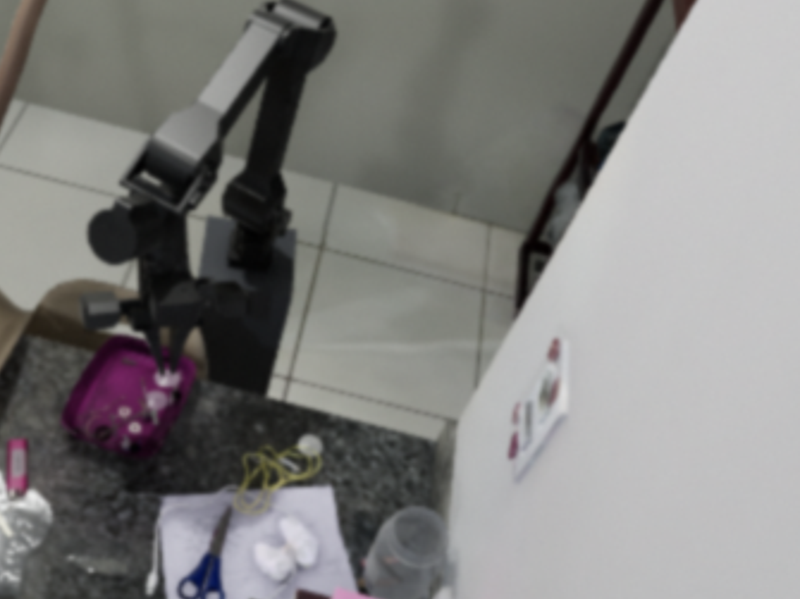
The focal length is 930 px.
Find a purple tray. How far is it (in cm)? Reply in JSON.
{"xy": [82, 399], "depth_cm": 117.7}
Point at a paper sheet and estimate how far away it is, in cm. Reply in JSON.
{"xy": [311, 507], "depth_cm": 114.1}
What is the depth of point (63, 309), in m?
1.265
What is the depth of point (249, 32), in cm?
101.2
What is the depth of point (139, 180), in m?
0.962
